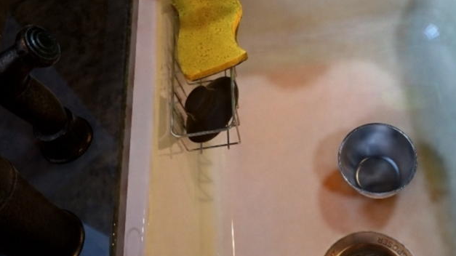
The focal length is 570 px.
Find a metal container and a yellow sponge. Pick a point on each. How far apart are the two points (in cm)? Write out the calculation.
Metal container: pixel (385, 166), depth ≈ 70.2 cm
Yellow sponge: pixel (200, 19), depth ≈ 66.7 cm
Difference across the image ≈ 28.6 cm
Depth difference = 70.2 − 66.7 = 3.5 cm
Straight-line distance = √(difference across the image² + depth difference²) = √(28.6² + 3.5²) = 28.8 cm
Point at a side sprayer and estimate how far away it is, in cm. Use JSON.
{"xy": [28, 92], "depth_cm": 44.2}
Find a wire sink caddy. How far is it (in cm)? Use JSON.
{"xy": [174, 134], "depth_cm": 59.1}
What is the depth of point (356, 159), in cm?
70.4
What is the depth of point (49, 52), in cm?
41.8
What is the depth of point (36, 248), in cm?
40.9
